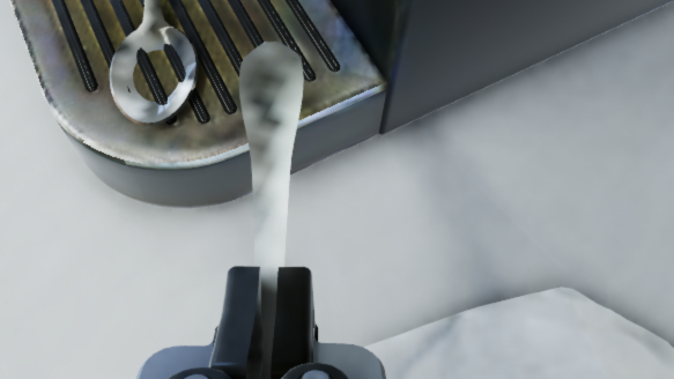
by how far is the metal spoon located at x=143, y=114 above or below the gripper axis in the wrist cam image
Reply in plain English.

Move 0.8 in up.

From the fingertips, how far forward (along the gripper axis) is the metal spoon located at x=143, y=114? Reply in plain English.

3.7 in.

Is the gripper more to the left than the metal spoon located at x=143, y=114 is? Return a boolean.

false

